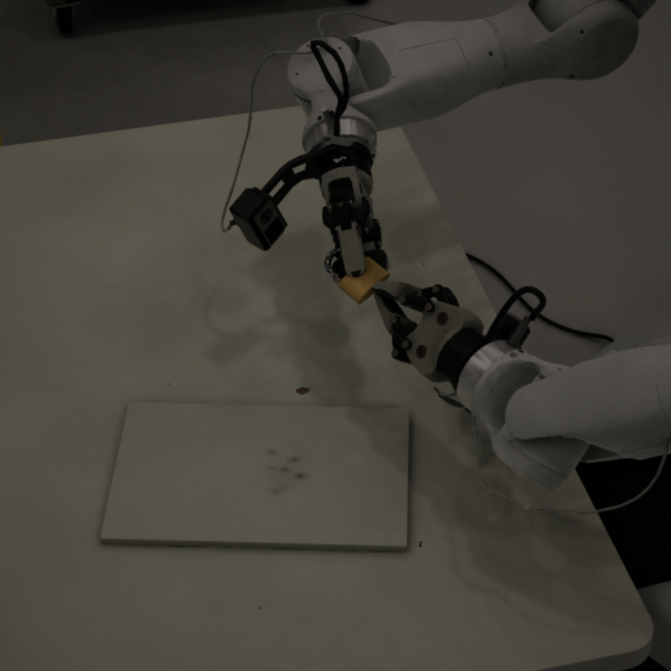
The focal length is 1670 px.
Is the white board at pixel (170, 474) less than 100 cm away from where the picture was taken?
No.
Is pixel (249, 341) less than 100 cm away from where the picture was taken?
No.
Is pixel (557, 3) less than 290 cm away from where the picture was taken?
Yes.
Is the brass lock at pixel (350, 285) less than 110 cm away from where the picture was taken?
No.
